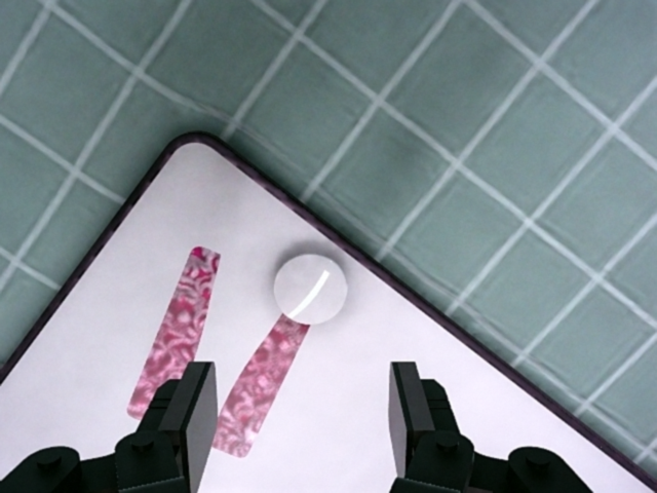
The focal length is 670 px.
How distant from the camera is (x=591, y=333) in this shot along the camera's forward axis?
287 mm

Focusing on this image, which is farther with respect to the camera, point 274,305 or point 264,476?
point 264,476

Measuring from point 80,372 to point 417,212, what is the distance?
0.157 meters

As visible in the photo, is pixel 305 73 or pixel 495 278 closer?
pixel 305 73

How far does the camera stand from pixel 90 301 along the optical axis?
0.276 metres

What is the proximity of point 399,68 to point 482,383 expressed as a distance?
13.6cm

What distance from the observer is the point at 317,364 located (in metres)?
0.284

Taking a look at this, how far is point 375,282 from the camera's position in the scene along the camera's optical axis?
273mm

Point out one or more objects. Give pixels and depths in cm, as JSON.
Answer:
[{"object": "round white disc", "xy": [306, 287], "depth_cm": 26.0}, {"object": "mottled pink strip", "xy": [182, 335], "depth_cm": 28.0}]

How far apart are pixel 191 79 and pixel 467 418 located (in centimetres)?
18.2

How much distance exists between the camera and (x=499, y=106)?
0.257m

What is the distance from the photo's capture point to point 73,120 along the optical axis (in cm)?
25.9

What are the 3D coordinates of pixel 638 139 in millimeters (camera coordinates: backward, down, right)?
(-260, -42, 120)

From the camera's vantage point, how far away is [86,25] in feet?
0.813

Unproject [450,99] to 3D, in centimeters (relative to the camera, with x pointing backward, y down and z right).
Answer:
(-25.6, -5.6, 4.6)

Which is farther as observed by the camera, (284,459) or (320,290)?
(284,459)

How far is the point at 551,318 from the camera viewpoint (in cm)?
28.5

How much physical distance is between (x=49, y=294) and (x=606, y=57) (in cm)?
24.0
